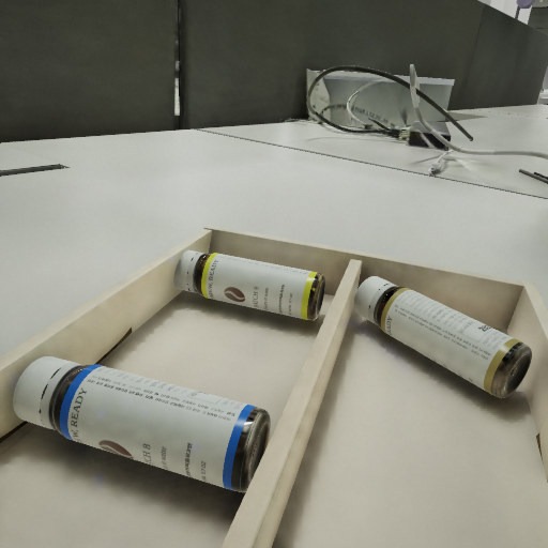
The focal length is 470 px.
Input: What depth does the camera see the grey cable located at column 436, row 133 at?
A. 614mm
B. 2628mm
C. 1271mm
Output: A.
Input: What is the true 3D distance from the white bottle located at column 472, row 346 to the spot at column 223, row 424?
A. 216mm
B. 109mm
C. 27mm
D. 55mm
Output: B.
Input: what depth is the white bottle located at column 472, row 346 at
A. 396mm
B. 186mm
Output: B.
Input: So how far away from us is the spot at column 184, row 409 in this picture?
A. 65mm
B. 15mm
C. 135mm
D. 32mm
Output: C.
Input: Tell me which of the spot at column 393, row 85 and the spot at column 223, row 424 sits nearer to the lens.
A. the spot at column 393, row 85
B. the spot at column 223, row 424
Output: B.
